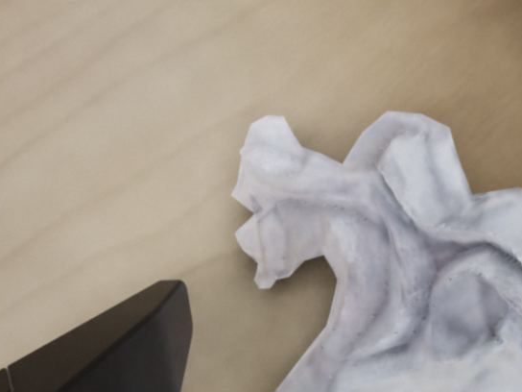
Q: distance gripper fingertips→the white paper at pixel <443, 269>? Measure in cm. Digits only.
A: 2.9
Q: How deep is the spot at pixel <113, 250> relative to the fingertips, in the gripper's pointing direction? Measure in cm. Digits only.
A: 6.1
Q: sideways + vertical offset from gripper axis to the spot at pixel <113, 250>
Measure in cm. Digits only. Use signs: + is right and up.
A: -8.0, -2.2
